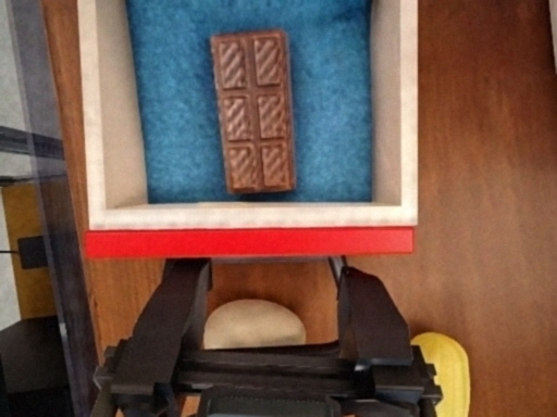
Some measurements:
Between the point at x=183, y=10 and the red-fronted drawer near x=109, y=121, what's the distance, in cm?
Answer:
About 5.3 cm apart.
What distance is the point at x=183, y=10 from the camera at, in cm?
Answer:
13.6 cm or so.
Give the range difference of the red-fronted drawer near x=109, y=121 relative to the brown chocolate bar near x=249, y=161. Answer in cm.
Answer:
Depth difference is -2.2 cm.
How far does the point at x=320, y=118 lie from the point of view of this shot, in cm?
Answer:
It's 15.0 cm away.
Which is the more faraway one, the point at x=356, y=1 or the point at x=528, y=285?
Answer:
The point at x=528, y=285 is deeper.
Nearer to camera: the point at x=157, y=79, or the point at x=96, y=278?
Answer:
I'd say the point at x=157, y=79.
